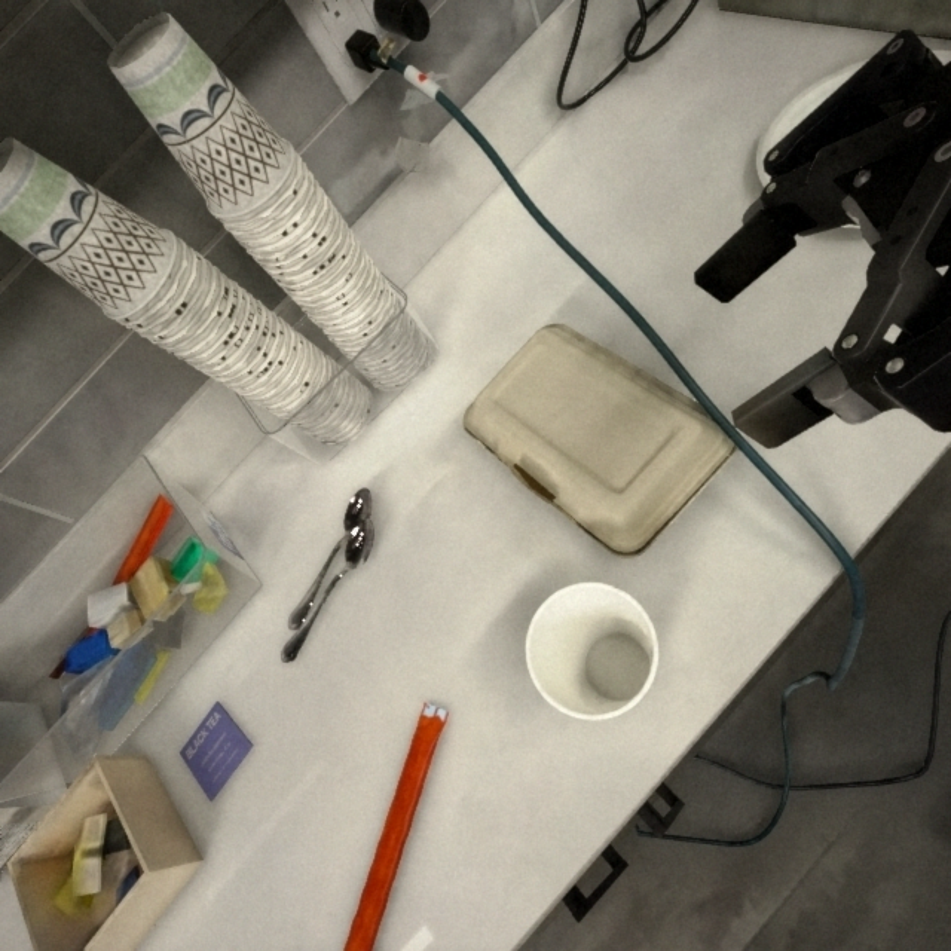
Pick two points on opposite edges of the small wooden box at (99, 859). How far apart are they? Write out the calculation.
True size ≈ 15.3 cm
Edge pixels: (46, 815), (163, 912)
Apparent size = √((163 - 46)² + (912 - 815)²) = 152 px
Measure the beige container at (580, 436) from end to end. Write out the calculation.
True size ≈ 21.1 cm
Edge pixels: (514, 356), (683, 510)
Apparent size = √((683 - 514)² + (510 - 356)²) = 229 px
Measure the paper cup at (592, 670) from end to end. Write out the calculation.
True size ≈ 9.0 cm
Edge pixels: (592, 582), (592, 720)
Apparent size = 720 - 582 = 138 px
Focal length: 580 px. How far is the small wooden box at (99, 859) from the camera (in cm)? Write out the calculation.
Distance = focal length × true size / apparent size = 580 × 15.3 / 152 = 58.4 cm
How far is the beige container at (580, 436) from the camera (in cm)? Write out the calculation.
Distance = focal length × true size / apparent size = 580 × 21.1 / 229 = 53.4 cm
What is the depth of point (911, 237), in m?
0.16
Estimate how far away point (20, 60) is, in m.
0.44
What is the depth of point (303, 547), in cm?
66.8
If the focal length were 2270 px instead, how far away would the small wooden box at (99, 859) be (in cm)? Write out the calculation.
Distance = focal length × true size / apparent size = 2270 × 15.3 / 152 = 228.5 cm
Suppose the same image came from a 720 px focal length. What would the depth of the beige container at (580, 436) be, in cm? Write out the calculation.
Distance = focal length × true size / apparent size = 720 × 21.1 / 229 = 66.3 cm
